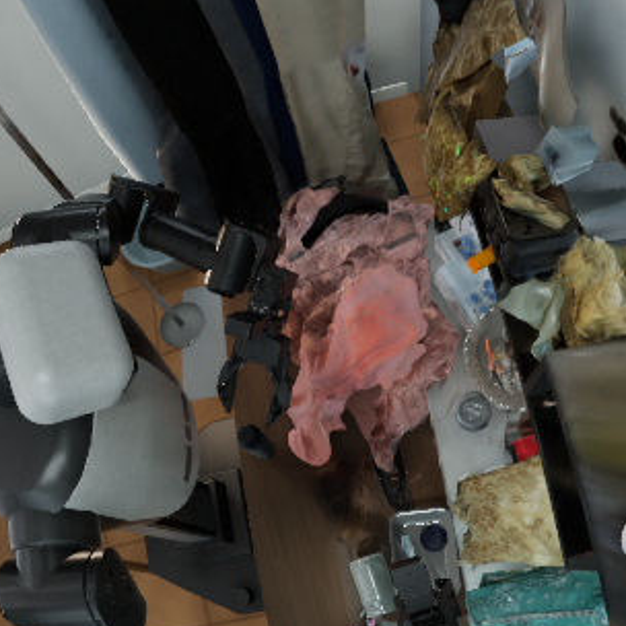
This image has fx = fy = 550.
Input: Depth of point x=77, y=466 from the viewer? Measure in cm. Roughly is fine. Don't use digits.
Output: Fifty centimetres.
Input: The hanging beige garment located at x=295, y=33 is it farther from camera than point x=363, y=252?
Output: No.
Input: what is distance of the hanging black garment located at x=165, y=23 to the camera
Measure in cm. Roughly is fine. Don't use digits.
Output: Seventy-eight centimetres.
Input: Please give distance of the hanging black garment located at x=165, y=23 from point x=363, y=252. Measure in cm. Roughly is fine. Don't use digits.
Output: Sixty-two centimetres.
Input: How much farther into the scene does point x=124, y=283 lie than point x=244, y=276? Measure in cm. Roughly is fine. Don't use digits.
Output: One hundred thirty-eight centimetres.
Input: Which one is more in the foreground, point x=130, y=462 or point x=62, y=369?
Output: Point x=62, y=369.
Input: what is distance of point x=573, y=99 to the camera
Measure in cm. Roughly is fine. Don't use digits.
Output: Sixty-five centimetres.
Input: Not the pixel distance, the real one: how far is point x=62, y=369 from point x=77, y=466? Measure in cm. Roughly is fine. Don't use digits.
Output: Fourteen centimetres.
